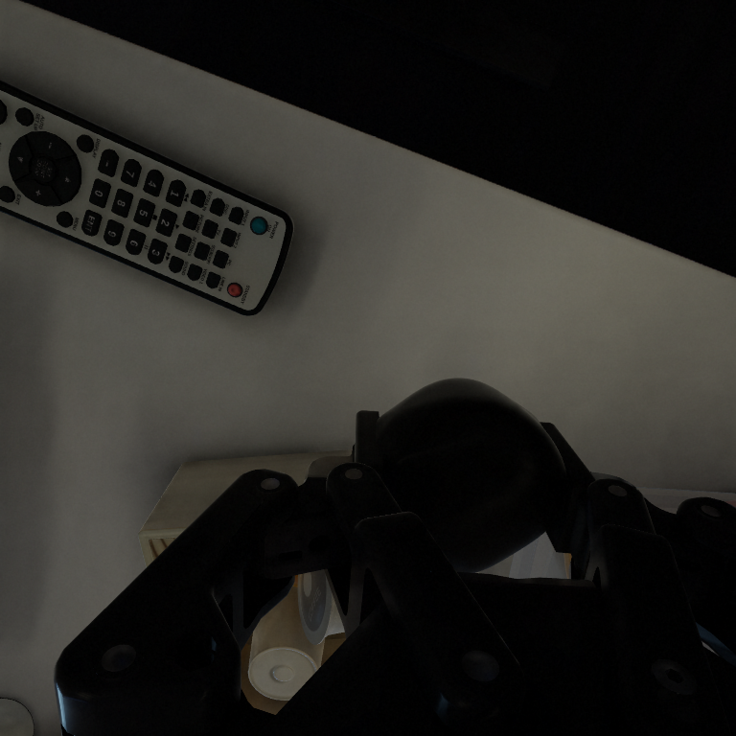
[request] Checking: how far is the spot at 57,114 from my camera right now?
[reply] ~8.6 inches.
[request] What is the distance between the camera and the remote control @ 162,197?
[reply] ~9.0 inches.
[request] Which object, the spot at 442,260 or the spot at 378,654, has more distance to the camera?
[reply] The spot at 442,260.
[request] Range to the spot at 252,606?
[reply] ~4.4 inches.
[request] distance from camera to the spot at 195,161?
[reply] ~9.6 inches.
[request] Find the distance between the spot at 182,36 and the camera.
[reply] ~34.7 inches.
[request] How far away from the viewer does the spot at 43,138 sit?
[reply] ~8.7 inches.
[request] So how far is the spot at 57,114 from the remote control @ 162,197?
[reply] ~2.0 inches.
